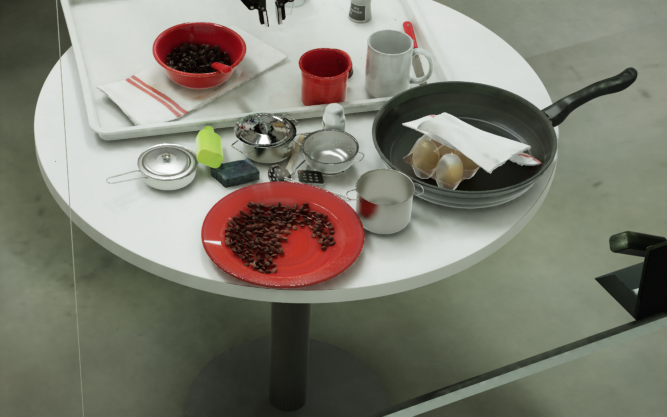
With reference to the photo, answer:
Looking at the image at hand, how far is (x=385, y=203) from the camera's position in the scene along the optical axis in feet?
10.145

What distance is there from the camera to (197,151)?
10.241ft

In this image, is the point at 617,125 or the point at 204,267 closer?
the point at 204,267

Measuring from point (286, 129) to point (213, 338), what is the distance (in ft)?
2.730

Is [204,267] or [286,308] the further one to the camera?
[286,308]

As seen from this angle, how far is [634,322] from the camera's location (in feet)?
10.246

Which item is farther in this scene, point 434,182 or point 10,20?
point 10,20

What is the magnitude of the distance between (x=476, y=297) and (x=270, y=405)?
0.571 metres

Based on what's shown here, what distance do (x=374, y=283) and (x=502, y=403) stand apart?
36.04 inches

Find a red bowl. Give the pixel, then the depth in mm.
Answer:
(168, 44), 3348 mm

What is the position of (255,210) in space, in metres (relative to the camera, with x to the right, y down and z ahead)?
(-0.126, 0.004, 3.058)

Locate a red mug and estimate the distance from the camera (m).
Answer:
(318, 78), 3.220 m

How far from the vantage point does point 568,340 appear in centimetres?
392.4

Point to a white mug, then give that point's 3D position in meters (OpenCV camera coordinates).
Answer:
(383, 71), at (0.086, -0.238, 3.272)

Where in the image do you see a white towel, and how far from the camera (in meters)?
[489, 147], 3.064 meters

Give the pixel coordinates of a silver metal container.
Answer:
[381, 216]

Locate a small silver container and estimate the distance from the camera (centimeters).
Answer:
(333,158), 317.1 centimeters

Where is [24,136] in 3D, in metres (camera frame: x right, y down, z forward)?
(-0.718, -0.168, 4.387)

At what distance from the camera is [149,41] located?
3422mm

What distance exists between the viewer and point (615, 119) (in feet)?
14.877

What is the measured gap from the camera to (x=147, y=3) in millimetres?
3517

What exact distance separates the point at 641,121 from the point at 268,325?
115.7 centimetres

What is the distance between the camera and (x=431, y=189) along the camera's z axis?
10.001 ft
